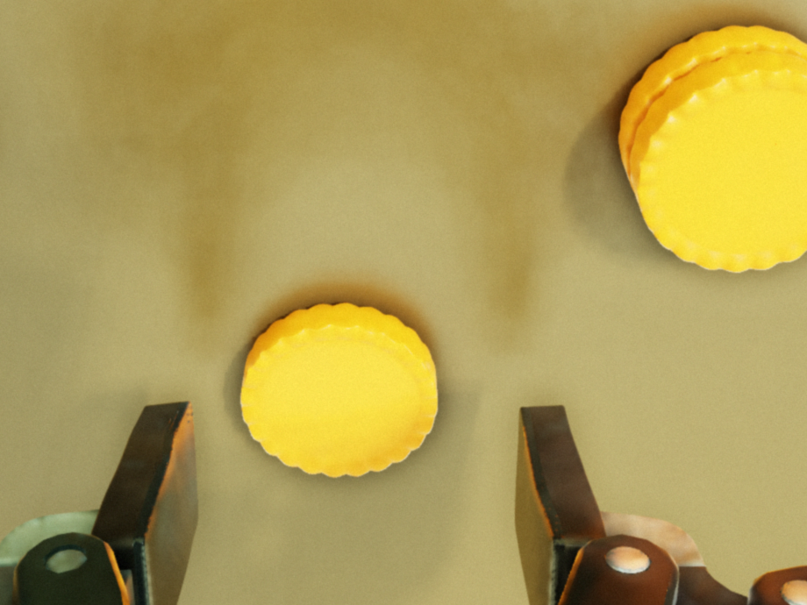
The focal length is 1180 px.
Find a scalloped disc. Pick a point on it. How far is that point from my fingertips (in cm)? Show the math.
Where the fingertips would meet: pixel (357, 453), depth ~ 18.4 cm
Scalloped disc: pixel (366, 407), depth ~ 19.3 cm
Forward = object depth - fingertip depth = 19.3 - 18.4 = 0.9 cm
Right of the fingertips ~ 0.1 cm
Down from the fingertips ~ -0.6 cm
Distance = sqrt(forward**2 + right**2 + down**2) = sqrt(0.9**2 + 0.1**2 + (-0.6)**2) = 1.1 cm
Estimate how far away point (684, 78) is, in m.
0.160
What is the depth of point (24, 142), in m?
0.175
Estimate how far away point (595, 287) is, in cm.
18.9
